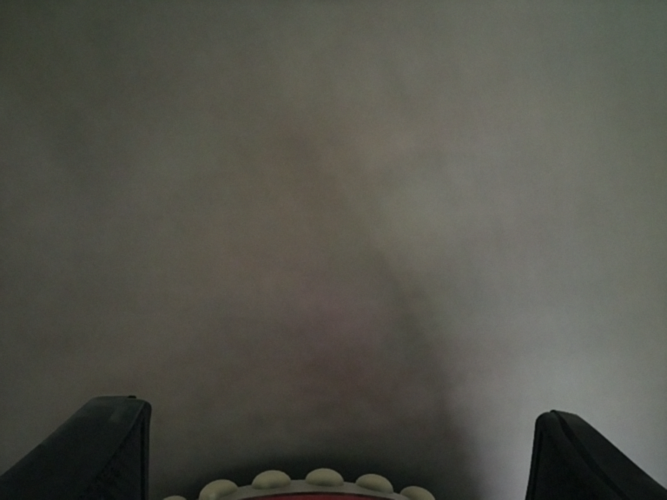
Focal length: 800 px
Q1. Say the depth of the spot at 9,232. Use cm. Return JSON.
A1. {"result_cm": 14.7}

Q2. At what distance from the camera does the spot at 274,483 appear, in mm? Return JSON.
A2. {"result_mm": 175}

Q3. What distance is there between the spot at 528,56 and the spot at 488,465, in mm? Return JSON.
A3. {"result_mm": 102}

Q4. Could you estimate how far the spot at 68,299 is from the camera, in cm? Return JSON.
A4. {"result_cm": 15.6}

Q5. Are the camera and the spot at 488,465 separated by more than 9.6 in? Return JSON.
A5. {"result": false}

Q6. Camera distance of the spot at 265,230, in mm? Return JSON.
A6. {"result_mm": 153}

